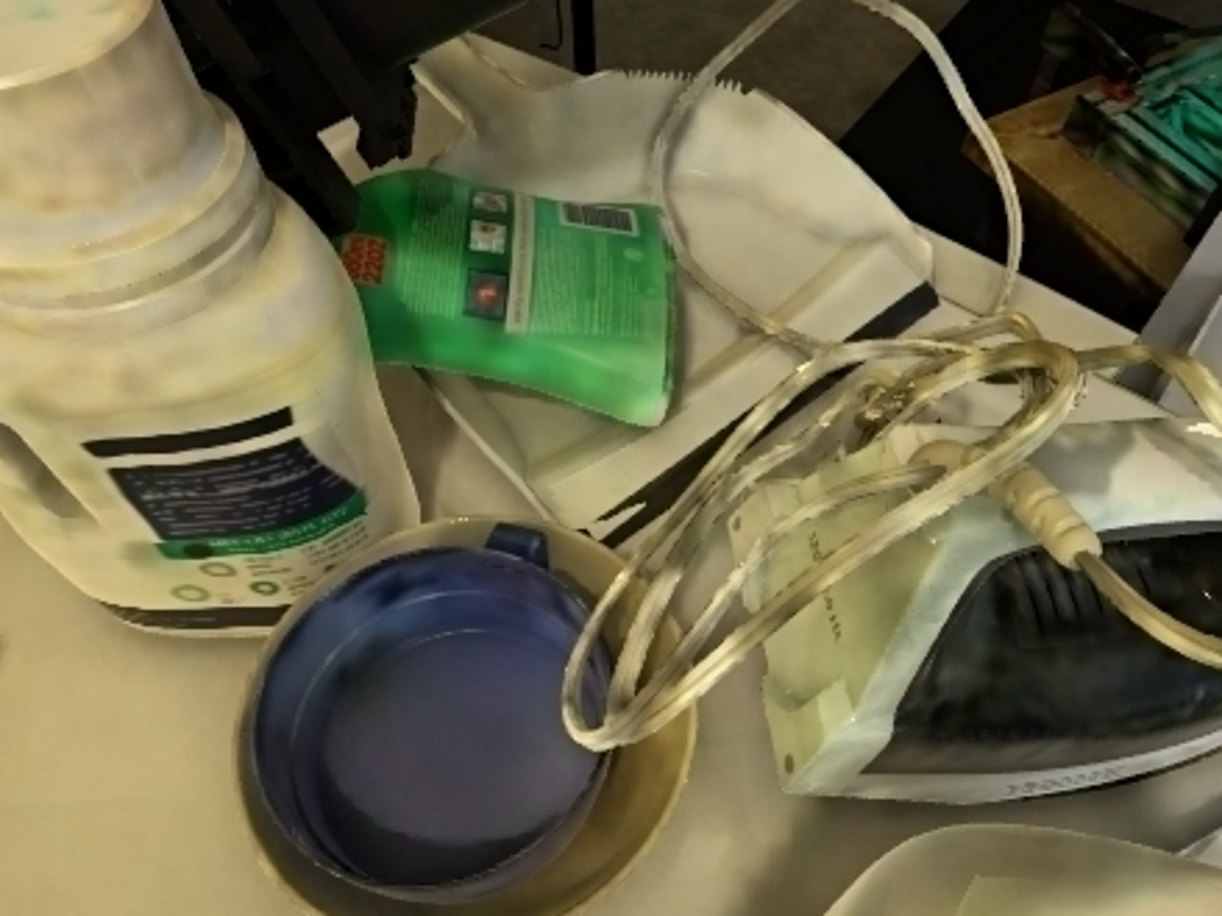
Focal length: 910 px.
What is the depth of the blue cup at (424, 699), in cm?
28.3
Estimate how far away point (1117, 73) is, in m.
0.794
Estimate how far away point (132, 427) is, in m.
0.239
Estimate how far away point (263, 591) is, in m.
0.318
